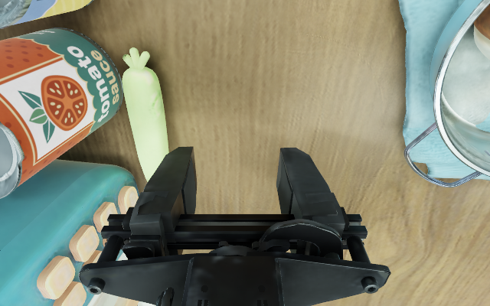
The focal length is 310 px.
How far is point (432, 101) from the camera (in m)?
0.161
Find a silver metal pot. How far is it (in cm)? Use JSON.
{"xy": [452, 77], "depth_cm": 15.2}
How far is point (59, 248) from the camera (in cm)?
16.5
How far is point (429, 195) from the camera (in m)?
0.200
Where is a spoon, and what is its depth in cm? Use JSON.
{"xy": [145, 99], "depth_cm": 18.1}
